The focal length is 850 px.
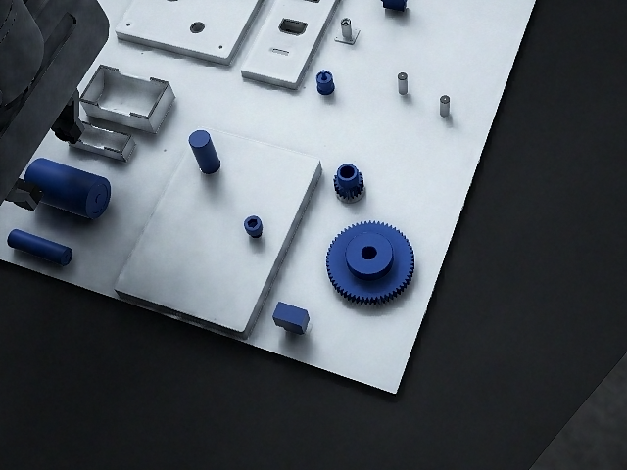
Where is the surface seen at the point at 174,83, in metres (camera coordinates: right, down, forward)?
(-0.117, -0.128, 0.719)

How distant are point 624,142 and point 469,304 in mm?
181

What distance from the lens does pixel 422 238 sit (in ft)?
2.048

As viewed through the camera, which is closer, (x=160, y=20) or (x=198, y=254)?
(x=198, y=254)

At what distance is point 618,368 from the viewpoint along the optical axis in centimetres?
134.6

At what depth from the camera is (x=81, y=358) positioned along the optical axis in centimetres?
61.7

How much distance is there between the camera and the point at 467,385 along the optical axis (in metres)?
0.576

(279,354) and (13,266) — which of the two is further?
(13,266)

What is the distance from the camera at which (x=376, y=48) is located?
71.2cm

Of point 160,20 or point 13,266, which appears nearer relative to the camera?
point 13,266

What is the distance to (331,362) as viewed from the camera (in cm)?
58.8

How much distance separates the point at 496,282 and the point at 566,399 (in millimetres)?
95

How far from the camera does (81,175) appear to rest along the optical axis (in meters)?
0.646

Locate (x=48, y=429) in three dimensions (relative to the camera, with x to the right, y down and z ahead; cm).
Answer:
(-18.5, 13.6, 59.5)

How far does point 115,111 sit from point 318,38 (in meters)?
0.180

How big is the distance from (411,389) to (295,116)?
9.60 inches

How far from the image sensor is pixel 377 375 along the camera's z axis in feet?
1.902
